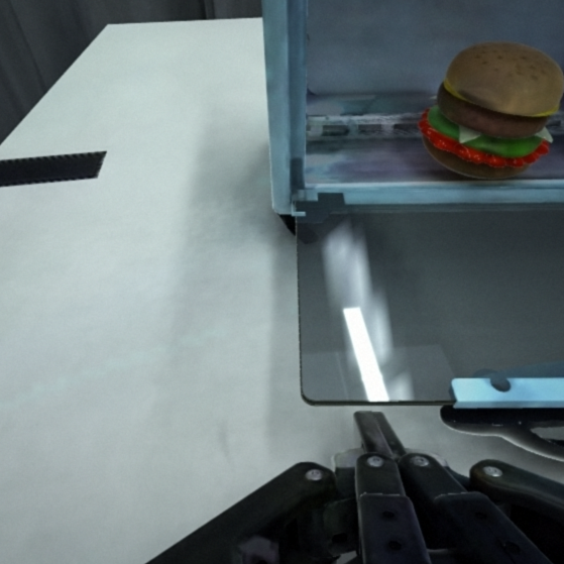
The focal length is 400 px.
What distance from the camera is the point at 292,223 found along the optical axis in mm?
285

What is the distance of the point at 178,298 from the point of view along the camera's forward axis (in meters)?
0.247

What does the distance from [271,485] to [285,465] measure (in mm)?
76

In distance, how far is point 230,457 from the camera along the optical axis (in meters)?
0.177

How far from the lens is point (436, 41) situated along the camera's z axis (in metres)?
0.341

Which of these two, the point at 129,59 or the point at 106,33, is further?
the point at 106,33

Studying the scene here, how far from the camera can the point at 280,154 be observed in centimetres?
22.8

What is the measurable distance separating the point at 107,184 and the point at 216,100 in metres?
0.194

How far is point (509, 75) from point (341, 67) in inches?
6.80

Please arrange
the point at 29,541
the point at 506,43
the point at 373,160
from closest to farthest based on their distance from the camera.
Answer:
the point at 29,541
the point at 506,43
the point at 373,160

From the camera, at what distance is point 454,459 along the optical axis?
0.569 ft

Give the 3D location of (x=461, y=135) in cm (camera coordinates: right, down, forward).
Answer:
(10.6, -8.6, 23.8)

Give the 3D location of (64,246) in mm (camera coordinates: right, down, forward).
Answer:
(-154, -25, 286)

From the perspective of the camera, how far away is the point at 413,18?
330 mm

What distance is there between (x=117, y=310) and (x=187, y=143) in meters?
0.216

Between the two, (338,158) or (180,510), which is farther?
(338,158)

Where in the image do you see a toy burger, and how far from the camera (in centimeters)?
(478,138), 24.0 centimeters

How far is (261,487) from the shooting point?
0.337ft
